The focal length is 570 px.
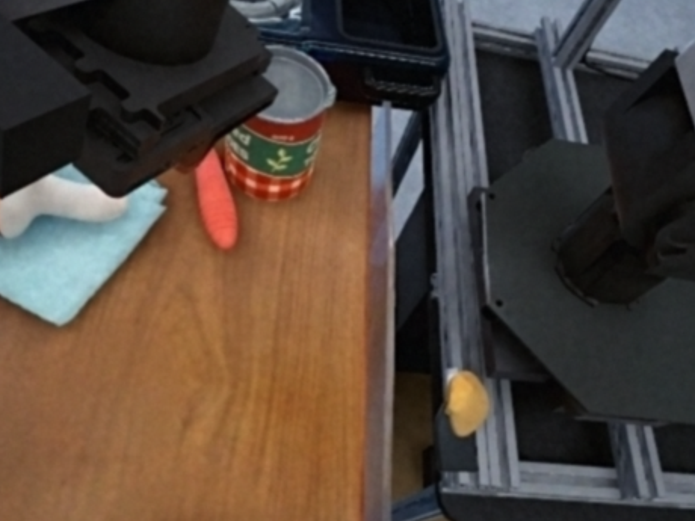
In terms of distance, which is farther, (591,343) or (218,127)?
(591,343)

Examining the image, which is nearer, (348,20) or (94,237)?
(94,237)

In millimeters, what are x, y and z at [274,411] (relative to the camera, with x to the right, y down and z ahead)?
(-44, 91, 345)

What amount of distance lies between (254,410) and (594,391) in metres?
0.20

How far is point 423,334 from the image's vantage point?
79.3 cm

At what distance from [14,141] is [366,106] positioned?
1.241ft

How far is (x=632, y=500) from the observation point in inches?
14.77

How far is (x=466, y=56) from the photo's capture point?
53.8cm

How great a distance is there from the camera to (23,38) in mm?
144

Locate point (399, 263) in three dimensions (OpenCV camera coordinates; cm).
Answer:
(7.6, 0.5, 83.6)

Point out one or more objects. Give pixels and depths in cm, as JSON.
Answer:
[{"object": "red-handled spoon", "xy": [222, 206], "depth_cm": 38.7}]

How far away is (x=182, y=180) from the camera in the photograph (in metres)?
0.41

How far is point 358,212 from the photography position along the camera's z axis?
0.43 metres

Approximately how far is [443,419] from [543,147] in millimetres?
206

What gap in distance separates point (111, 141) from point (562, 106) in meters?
0.44

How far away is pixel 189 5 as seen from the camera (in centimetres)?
19.1

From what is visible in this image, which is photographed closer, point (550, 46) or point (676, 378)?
point (676, 378)

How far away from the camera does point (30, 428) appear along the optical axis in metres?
0.32
